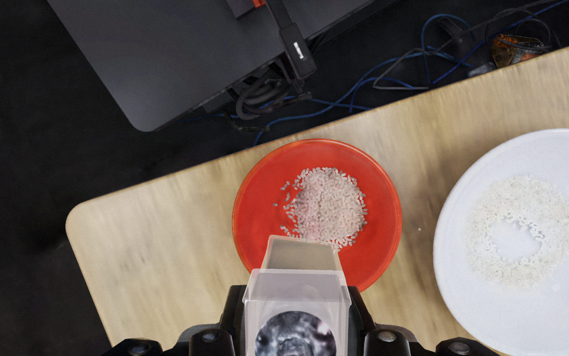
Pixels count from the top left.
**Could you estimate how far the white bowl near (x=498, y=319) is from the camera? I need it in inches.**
I'd say 11.7 in.

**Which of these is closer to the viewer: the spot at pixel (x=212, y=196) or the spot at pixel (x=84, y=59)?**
The spot at pixel (x=212, y=196) is closest.

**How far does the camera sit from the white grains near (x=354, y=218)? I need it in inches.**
It's 11.7 in away.

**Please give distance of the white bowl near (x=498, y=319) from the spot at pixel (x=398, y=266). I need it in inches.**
Just about 3.1 in.

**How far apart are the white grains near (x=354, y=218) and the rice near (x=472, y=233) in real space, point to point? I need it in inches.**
That's roughly 3.7 in.

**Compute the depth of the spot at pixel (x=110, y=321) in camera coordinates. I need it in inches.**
The camera is 12.9 in from the spot at pixel (x=110, y=321).

